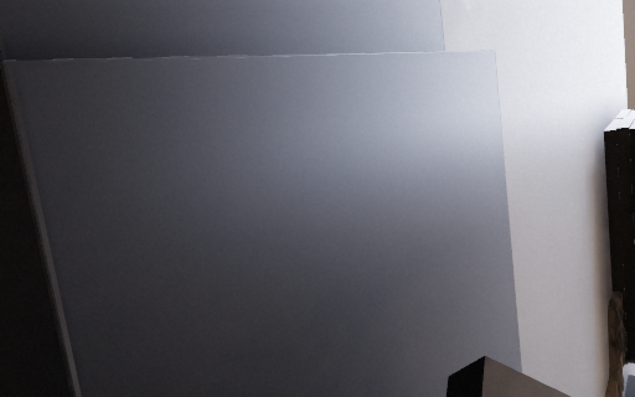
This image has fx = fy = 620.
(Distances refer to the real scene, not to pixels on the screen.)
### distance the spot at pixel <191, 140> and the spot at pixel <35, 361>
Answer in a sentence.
The spot at pixel <35, 361> lies at a distance from the spot at pixel <191, 140> of about 0.031m.

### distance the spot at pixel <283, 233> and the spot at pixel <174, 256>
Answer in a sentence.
The spot at pixel <174, 256> lies at a distance from the spot at pixel <283, 233> of about 0.023m.

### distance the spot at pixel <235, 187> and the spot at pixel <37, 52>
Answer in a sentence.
The spot at pixel <37, 52> lies at a distance from the spot at pixel <235, 187> of about 0.030m.

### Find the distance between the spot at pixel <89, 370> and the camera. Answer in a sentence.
The depth at the spot at pixel <89, 370> is 0.063m.

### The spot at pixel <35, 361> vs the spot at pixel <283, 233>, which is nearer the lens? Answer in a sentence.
Checking the spot at pixel <35, 361> against the spot at pixel <283, 233>, the one with less depth is the spot at pixel <35, 361>.

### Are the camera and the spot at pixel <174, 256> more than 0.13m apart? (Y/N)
N

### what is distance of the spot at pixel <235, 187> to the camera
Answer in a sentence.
The spot at pixel <235, 187> has a depth from the camera of 0.085m.

